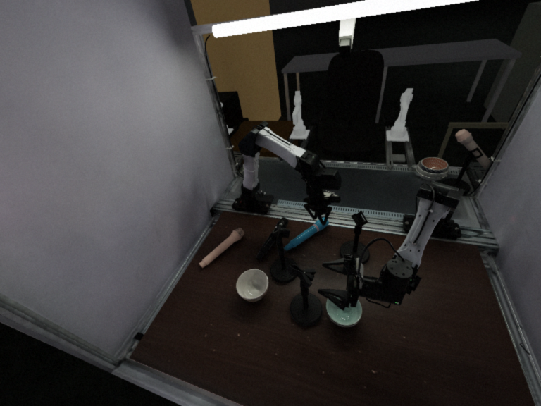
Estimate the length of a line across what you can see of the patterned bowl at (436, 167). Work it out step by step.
Physical span ≈ 12.4 cm
Edge pixels: (421, 165), (447, 165)
Span in pixels = 447 - 421 = 26 px
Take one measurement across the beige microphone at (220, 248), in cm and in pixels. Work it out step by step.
Physical span ≈ 23.3 cm
Edge pixels: (201, 267), (242, 229)
Span in pixels = sqrt((242 - 201)^2 + (267 - 229)^2) = 56 px
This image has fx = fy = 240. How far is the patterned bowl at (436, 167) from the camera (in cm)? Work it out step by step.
Distance = focal length * physical span / span in pixels = 240 * 12.4 / 26 = 114.5 cm
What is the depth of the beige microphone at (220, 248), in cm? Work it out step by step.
Distance = focal length * physical span / span in pixels = 240 * 23.3 / 56 = 99.9 cm
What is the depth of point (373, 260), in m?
0.928
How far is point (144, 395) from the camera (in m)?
1.345
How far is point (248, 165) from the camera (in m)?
1.012
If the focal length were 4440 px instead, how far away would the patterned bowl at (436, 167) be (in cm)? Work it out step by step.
Distance = focal length * physical span / span in pixels = 4440 * 12.4 / 26 = 2117.5 cm
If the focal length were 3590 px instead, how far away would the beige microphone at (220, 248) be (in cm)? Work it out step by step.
Distance = focal length * physical span / span in pixels = 3590 * 23.3 / 56 = 1493.7 cm
